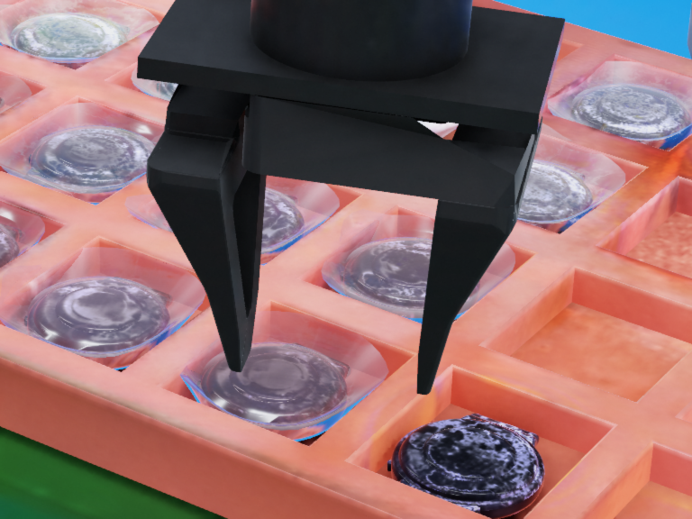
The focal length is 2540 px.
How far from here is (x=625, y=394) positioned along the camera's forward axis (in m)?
0.841

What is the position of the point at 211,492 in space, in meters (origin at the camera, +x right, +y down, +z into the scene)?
(-0.042, 0.072, 0.787)

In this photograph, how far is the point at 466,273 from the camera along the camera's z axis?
65.9 cm

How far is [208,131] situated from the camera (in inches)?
26.22

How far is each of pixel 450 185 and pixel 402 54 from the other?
3.5cm

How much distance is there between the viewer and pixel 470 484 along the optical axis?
77.3 cm

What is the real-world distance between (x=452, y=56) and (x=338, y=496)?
16.9 cm

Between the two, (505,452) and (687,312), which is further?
(687,312)

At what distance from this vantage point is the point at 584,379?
847 mm

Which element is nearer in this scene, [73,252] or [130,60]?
[73,252]

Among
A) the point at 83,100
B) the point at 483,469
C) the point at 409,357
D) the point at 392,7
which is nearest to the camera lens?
the point at 392,7

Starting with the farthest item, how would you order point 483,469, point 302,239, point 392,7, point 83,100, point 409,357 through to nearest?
1. point 83,100
2. point 302,239
3. point 409,357
4. point 483,469
5. point 392,7

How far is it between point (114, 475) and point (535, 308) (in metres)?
0.158

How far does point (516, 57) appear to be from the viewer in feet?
2.158

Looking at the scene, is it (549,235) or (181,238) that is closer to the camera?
(181,238)

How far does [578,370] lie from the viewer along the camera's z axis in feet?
2.794

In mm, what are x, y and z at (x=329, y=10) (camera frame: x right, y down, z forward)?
(-4, -62, 629)

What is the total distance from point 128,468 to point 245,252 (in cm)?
12.7

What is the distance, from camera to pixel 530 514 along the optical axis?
75.6 cm

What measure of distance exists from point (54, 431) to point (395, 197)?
6.74 inches

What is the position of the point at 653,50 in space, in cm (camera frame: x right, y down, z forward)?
(12.6, -8.5, 103.7)

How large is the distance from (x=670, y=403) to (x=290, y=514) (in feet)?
0.429

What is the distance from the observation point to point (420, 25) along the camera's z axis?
0.634 meters
